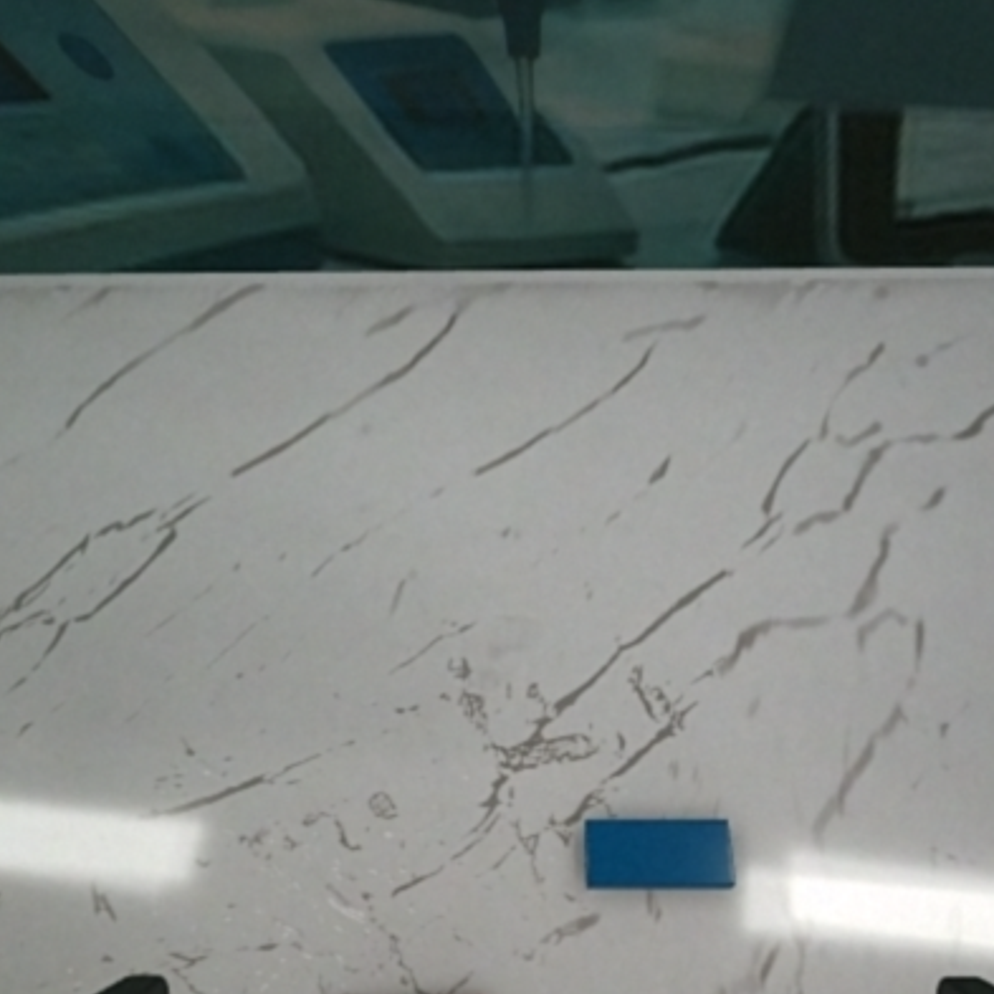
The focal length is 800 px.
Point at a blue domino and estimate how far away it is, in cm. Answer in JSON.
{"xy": [643, 866], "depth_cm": 23.5}
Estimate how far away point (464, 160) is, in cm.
54.1
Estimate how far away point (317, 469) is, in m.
0.321
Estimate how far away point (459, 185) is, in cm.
56.1
